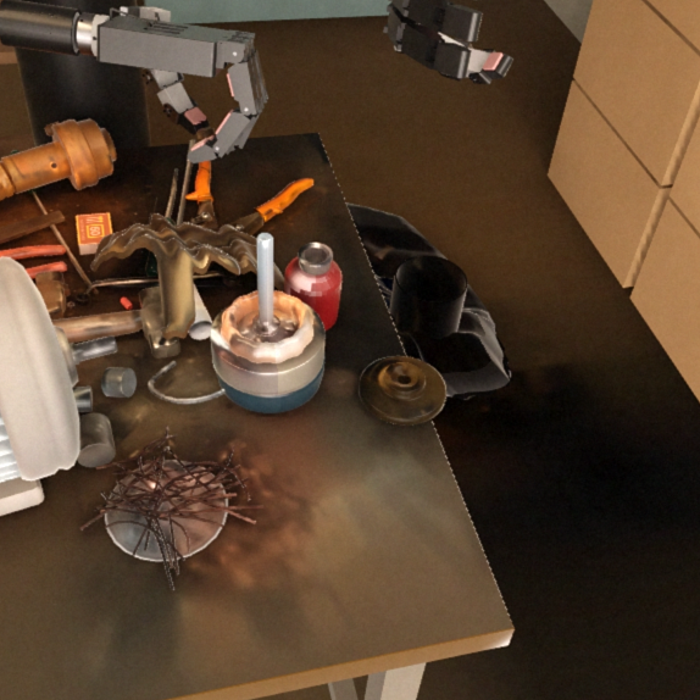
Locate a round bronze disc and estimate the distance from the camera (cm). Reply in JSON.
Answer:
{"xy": [420, 393], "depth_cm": 92.9}

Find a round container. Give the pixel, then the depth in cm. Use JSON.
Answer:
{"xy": [262, 365], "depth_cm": 87.3}

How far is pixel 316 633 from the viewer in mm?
753

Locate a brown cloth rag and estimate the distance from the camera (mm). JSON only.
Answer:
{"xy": [178, 309], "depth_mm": 954}

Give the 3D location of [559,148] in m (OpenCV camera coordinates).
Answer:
(0.586, -0.566, 2.514)

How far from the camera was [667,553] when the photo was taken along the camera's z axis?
5.623 feet

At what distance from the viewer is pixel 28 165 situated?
1.113m

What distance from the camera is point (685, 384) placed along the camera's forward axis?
2.038 m

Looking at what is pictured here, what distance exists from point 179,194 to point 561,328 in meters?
1.221

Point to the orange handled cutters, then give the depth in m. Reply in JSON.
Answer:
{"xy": [249, 225], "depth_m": 1.118}

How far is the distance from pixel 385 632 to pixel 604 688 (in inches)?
36.19

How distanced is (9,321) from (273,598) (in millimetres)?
318

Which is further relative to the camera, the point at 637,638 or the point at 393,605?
the point at 637,638

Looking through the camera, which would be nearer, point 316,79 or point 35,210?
point 35,210

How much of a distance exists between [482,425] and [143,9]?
1137mm

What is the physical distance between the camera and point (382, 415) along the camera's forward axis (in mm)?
916

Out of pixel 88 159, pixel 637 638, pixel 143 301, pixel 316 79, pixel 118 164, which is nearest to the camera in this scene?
pixel 143 301

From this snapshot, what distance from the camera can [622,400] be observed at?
199.0cm

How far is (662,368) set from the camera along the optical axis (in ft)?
6.789

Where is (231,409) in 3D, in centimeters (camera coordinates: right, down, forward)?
(-12.2, 6.1, 92.2)

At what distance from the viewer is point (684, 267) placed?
1997mm
